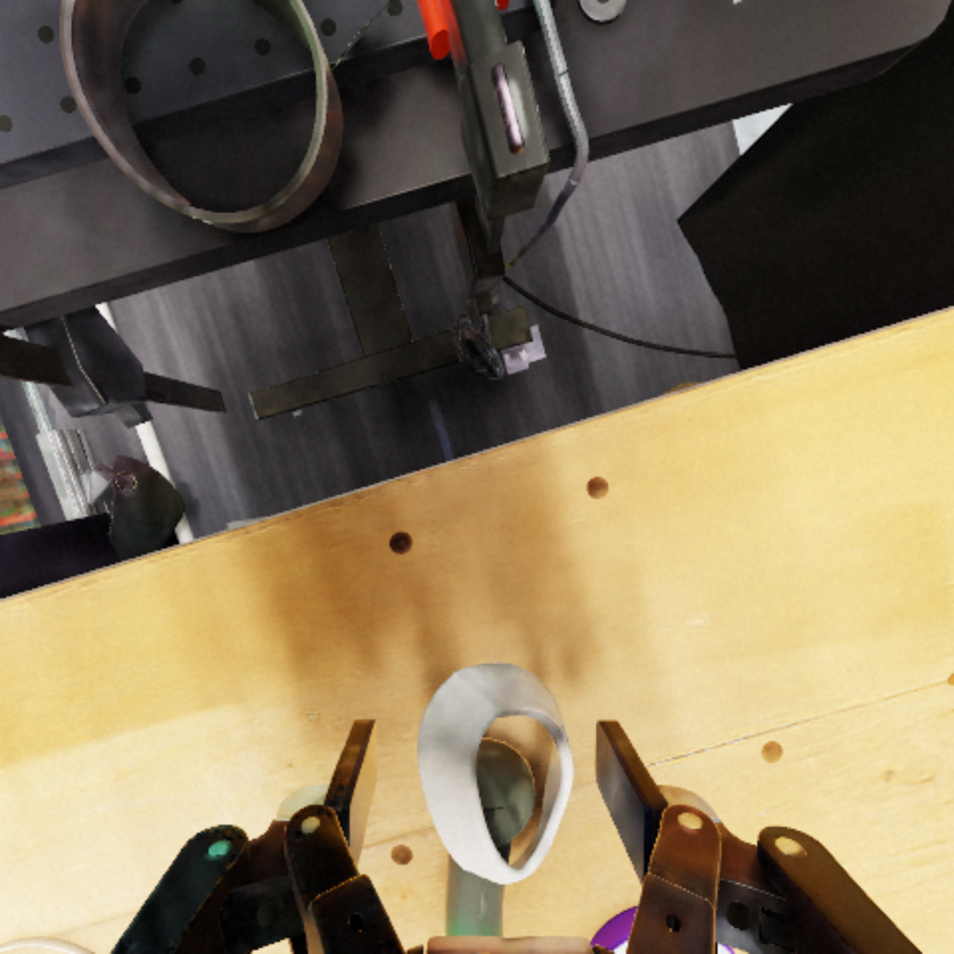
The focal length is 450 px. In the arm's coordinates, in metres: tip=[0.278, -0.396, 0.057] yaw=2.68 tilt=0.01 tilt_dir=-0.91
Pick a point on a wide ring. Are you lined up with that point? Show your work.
Wide ring: at (98, 38)
Where the gripper would land: (478, 687)
Offset right in the picture ≈ -0.127 m
Offset up in the picture ≈ 0.234 m
Picture right, in the arm's axes = (cos(yaw), sin(yaw)) = (cos(2.68), sin(2.68)) = (-0.895, 0.445)
Picture up, in the arm's axes = (-sin(yaw), cos(yaw)) = (-0.445, -0.895)
Move = offset right × picture right + offset up × picture up = -0.127 × (-0.895, 0.445) + 0.234 × (-0.445, -0.895) = (0.010, -0.266) m
New position = tip + move = (0.278, -0.396) + (0.010, -0.266) = (0.288, -0.662) m
Distance to move = √(0.010² + (-0.266)²) = 0.266 m
Lined up (within 0.02 m)? 0.266 ≥ 0.02, so no
